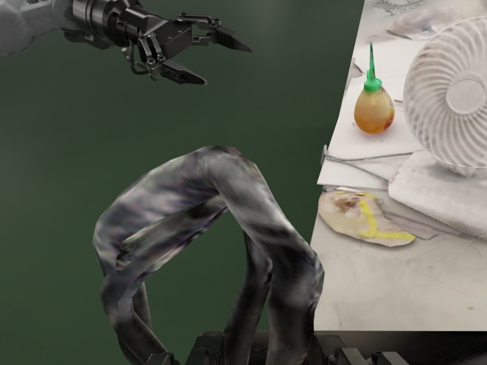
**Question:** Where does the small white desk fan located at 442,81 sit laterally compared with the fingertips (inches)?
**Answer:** Something like 8.1 inches right.

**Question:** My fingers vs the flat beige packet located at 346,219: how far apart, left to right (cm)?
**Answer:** Best guess: 11.5 centimetres right.

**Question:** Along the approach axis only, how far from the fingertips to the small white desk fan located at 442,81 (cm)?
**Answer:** That'd be 25.1 centimetres.

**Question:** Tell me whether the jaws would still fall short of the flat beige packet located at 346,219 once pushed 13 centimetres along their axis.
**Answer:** yes

